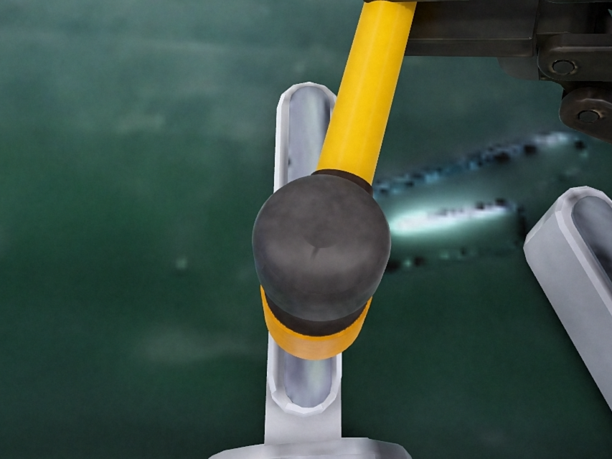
The estimated depth of pixel (602, 105) from the camera is 0.16 m.
From the hammer @ (337, 261) to pixel (288, 364) it is 0.08 m.
The range from the camera to pixel (327, 172) is 0.14 m.
